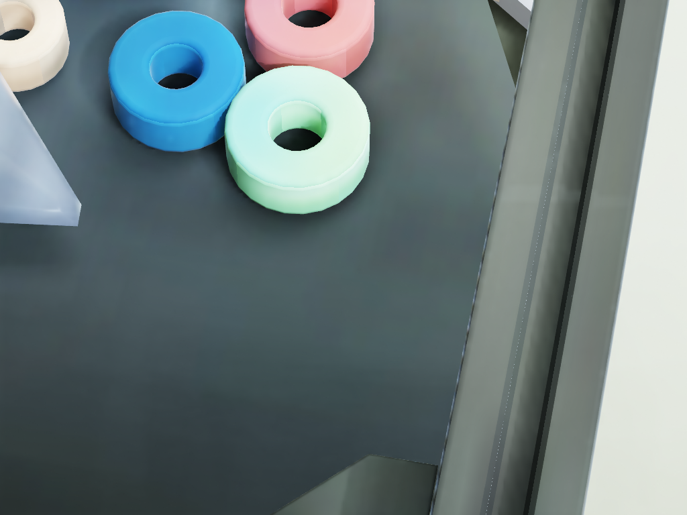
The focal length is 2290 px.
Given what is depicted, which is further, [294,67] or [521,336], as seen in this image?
[294,67]

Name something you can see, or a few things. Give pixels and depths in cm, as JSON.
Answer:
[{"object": "pale green toy ring", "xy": [249, 133], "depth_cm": 58.9}, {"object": "blue toy ring", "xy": [214, 62], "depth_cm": 59.9}]

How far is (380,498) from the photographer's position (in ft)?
1.053

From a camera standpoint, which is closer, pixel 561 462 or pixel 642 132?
pixel 561 462

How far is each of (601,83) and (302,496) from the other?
0.252 ft

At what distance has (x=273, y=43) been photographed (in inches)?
23.75

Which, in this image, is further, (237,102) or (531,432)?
(237,102)

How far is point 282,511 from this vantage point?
32.0 cm

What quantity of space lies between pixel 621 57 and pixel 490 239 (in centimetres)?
3.7

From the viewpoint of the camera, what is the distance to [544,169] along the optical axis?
1.072 feet

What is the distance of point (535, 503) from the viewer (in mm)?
302

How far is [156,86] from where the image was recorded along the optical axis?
1.954 feet

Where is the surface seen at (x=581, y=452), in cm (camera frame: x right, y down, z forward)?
(3.2, 2.6, 30.6)

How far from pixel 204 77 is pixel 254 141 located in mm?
23

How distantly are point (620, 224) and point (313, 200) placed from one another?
27.0 cm

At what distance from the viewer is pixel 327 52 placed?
0.602 meters

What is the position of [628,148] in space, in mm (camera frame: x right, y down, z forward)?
(41, -16, 328)

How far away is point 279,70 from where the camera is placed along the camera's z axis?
598mm
